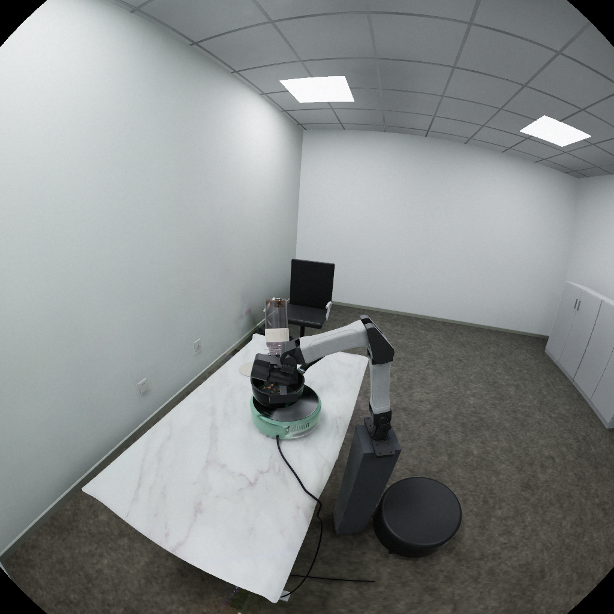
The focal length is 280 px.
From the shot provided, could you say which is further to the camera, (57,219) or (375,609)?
(57,219)

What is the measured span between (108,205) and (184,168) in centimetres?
70.2

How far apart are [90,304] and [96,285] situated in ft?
0.367

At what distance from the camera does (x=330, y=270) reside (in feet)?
8.654

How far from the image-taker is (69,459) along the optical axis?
98.9cm

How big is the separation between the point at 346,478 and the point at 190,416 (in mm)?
689

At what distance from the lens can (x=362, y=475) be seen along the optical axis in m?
0.879

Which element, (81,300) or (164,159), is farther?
(164,159)

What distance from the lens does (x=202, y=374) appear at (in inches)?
91.37

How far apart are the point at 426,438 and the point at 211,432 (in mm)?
1588

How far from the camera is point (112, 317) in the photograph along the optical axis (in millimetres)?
1330

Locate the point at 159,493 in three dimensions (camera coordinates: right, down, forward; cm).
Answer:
(-42.7, 53.7, 59.4)

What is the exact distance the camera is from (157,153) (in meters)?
1.387

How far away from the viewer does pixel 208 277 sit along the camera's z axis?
2.247 meters

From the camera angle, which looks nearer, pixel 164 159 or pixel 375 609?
pixel 375 609

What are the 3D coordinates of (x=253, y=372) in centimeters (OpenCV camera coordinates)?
(-14.7, 18.0, 74.3)

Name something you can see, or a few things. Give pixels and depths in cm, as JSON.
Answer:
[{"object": "clear bottle", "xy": [272, 336], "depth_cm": 91.4}, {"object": "office chair", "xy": [315, 306], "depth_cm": 279.9}]

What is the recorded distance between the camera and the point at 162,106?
127.9 centimetres
